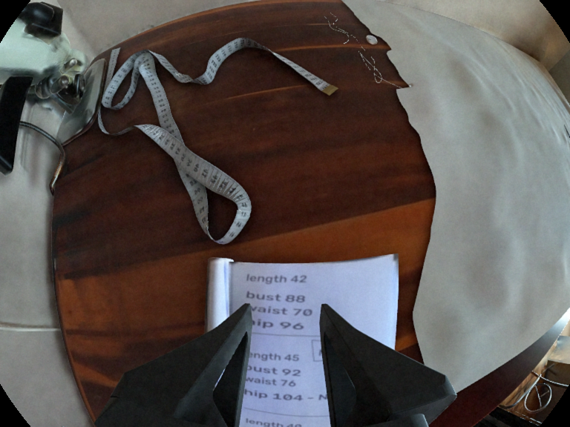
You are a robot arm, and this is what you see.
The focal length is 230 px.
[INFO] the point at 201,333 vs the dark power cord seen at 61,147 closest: the point at 201,333
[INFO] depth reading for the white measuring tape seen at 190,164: 195 millimetres
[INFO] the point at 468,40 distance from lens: 297 millimetres
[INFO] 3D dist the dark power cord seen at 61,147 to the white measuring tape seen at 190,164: 238 millimetres
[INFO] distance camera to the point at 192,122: 220 millimetres
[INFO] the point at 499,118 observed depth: 229 millimetres
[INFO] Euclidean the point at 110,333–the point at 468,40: 815 millimetres
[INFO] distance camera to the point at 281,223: 194 millimetres
